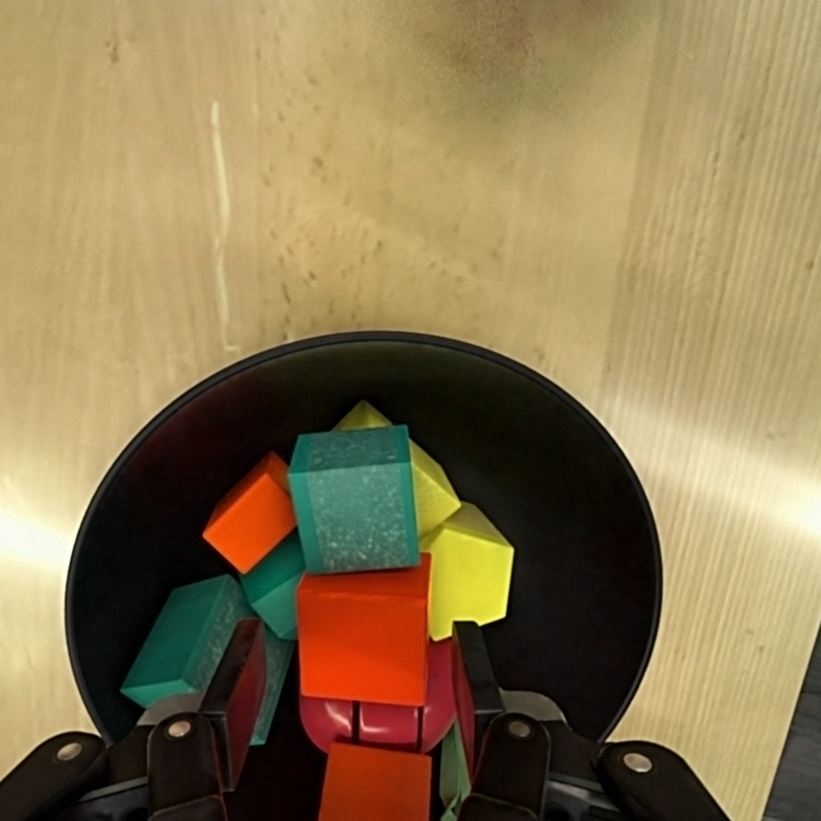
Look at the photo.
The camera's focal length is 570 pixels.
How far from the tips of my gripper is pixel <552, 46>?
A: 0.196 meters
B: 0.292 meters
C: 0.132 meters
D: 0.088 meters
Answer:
A: 0.196 meters
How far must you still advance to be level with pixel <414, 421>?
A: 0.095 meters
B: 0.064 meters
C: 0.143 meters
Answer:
B: 0.064 meters
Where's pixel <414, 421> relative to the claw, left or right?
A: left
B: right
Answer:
B: right
